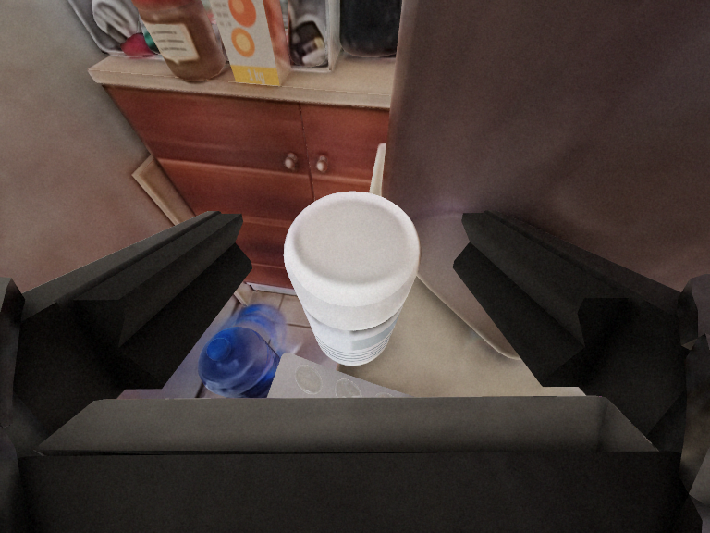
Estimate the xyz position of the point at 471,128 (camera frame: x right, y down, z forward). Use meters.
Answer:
(0.046, -0.054, 0.101)

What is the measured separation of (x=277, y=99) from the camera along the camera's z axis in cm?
41.2

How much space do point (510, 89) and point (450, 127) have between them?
0.027 meters

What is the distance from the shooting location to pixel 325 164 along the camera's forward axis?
0.470 m

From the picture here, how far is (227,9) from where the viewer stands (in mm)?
323

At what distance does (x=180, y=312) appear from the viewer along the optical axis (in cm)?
6.3

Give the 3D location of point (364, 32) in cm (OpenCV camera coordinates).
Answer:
(1.5, -36.1, 40.3)

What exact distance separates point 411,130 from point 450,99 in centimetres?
3.2

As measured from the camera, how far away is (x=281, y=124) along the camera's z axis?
442 mm

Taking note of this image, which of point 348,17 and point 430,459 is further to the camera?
point 348,17

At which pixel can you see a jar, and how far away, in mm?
(199,49), 364 mm

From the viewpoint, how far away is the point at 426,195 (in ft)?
0.465

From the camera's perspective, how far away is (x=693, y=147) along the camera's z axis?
0.064 metres

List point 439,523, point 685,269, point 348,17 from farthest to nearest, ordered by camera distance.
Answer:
point 348,17
point 685,269
point 439,523

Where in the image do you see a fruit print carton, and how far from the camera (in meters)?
(266,48), 0.351 meters

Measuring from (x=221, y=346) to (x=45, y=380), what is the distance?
70.4 cm

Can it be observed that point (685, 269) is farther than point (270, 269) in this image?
No

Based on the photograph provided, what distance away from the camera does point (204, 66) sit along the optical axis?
0.380 metres

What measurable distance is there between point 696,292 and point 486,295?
0.140 feet
